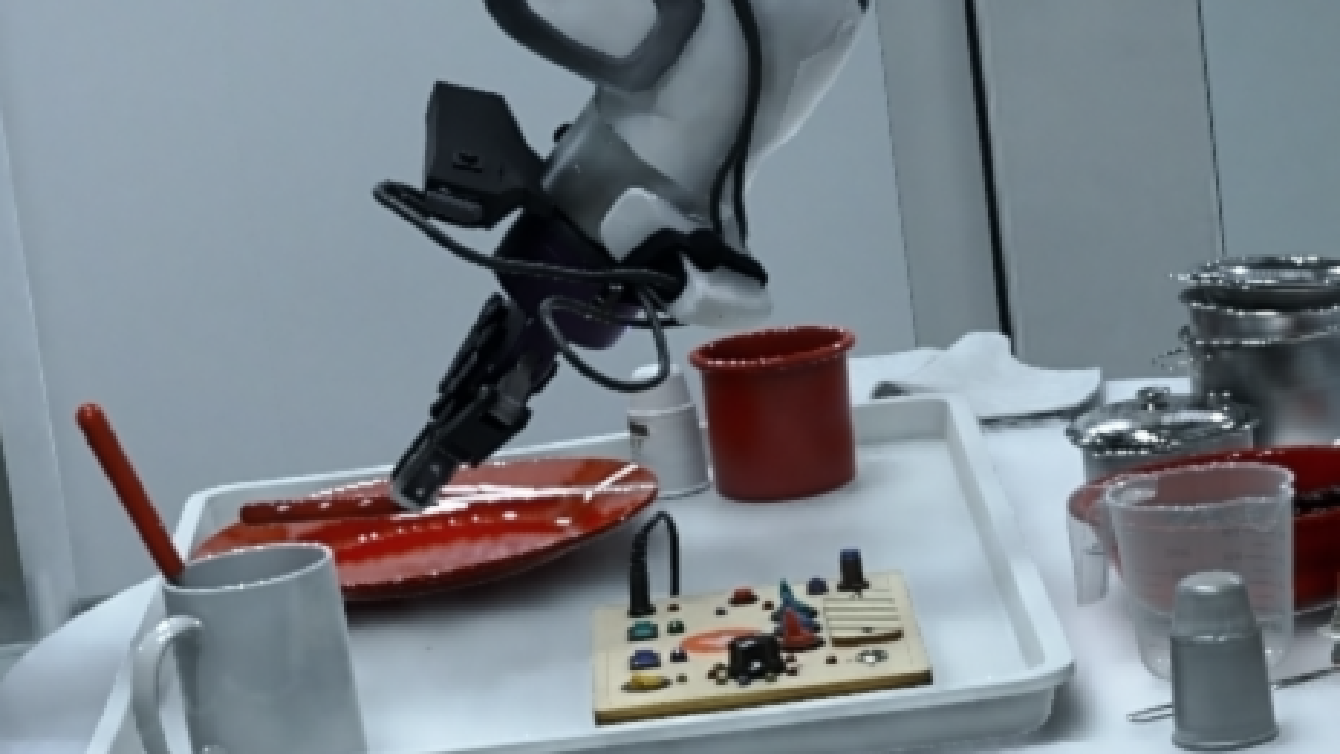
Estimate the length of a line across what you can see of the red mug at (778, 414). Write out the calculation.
True span ≈ 7.9 cm
Endpoints: (705, 416), (851, 413)
Span in the image = √((851 − 705)² + (416 − 413)²) = 146 px
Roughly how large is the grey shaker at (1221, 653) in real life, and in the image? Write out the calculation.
True span ≈ 7.5 cm
Endpoints: (1218, 572), (1226, 750)
Span in the image = √((1226 − 1218)² + (750 − 572)²) = 178 px
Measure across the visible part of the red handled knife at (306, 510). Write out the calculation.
True span ≈ 8.0 cm
Endpoints: (240, 514), (397, 505)
Span in the image = √((397 − 240)² + (514 − 505)²) = 157 px
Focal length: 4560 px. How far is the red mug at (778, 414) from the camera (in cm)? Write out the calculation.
Distance = focal length × true span / span in the image = 4560 × 7.9 / 146 = 246.7 cm
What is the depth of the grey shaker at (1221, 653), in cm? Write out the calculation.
Distance = focal length × true span / span in the image = 4560 × 7.5 / 178 = 192.1 cm
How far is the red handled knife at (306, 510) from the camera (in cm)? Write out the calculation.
Distance = focal length × true span / span in the image = 4560 × 8.0 / 157 = 232.4 cm
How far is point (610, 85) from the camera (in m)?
2.15
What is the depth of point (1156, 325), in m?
3.49
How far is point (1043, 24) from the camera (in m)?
3.44
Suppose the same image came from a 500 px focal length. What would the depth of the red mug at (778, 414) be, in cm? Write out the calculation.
Distance = focal length × true span / span in the image = 500 × 7.9 / 146 = 27.1 cm
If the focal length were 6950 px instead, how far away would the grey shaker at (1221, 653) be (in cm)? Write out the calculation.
Distance = focal length × true span / span in the image = 6950 × 7.5 / 178 = 292.8 cm
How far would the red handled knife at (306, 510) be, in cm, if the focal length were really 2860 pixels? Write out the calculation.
Distance = focal length × true span / span in the image = 2860 × 8.0 / 157 = 145.7 cm
